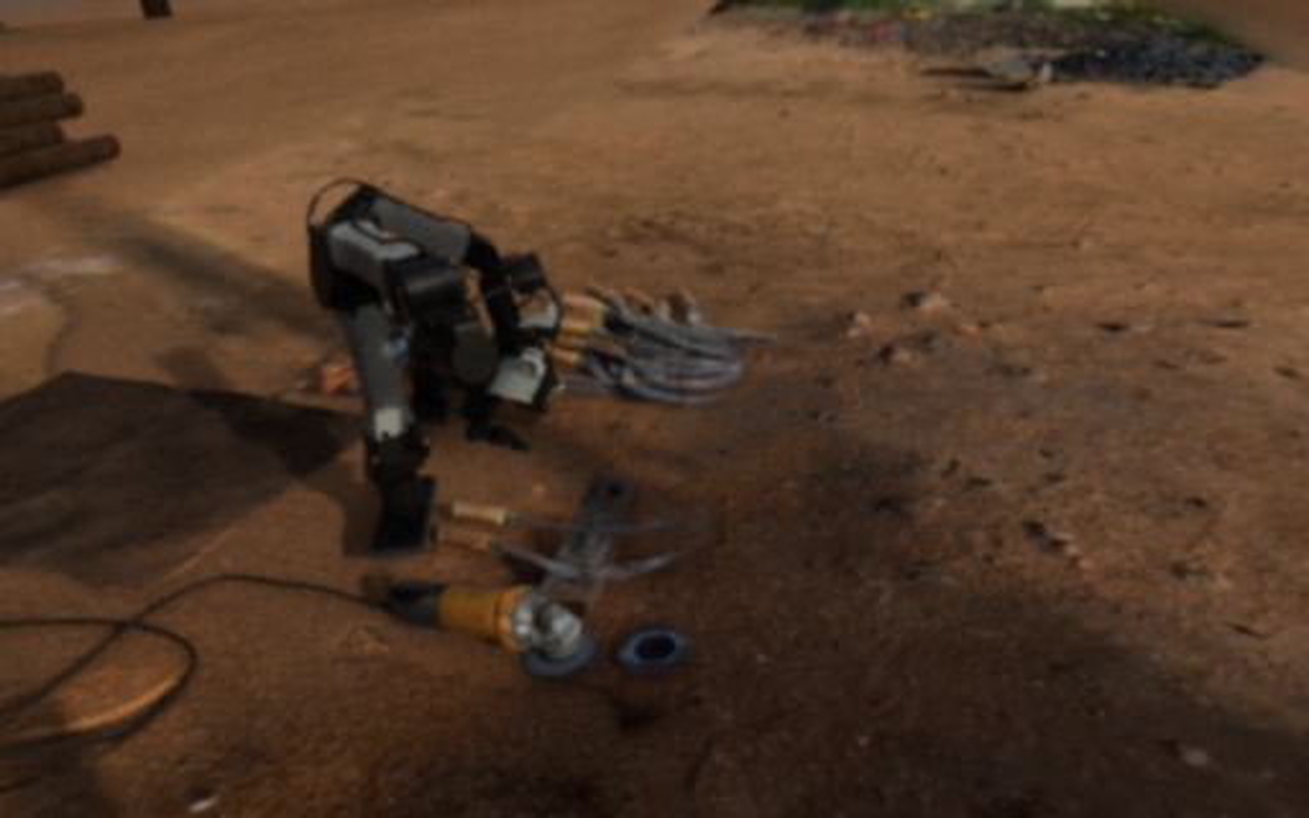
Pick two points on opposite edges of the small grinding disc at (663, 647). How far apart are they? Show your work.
Actual size ≈ 9.2 cm
Endpoints: (618, 658), (690, 641)
Apparent size = sqrt((690 - 618)^2 + (658 - 641)^2) = 74 px
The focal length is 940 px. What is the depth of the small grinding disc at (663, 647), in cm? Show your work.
Distance = focal length * actual size / apparent size = 940 * 9.2 / 74 = 116.9 cm
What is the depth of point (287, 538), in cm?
151.4
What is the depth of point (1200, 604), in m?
1.173
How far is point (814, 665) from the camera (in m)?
1.133
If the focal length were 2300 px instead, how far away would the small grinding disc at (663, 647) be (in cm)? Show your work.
Distance = focal length * actual size / apparent size = 2300 * 9.2 / 74 = 285.9 cm
